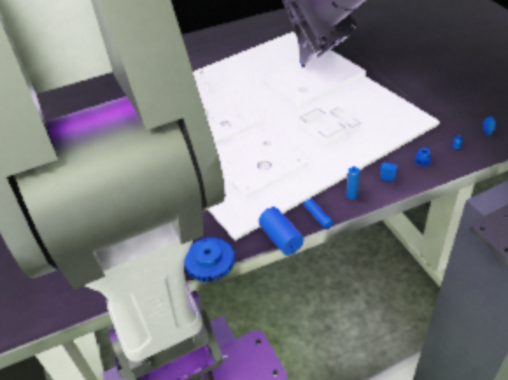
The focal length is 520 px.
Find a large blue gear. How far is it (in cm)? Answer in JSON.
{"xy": [212, 256], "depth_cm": 62.4}
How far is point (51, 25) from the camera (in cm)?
21.7
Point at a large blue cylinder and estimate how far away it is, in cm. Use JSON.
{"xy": [277, 233], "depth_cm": 63.5}
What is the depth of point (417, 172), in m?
0.742
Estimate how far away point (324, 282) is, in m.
1.533
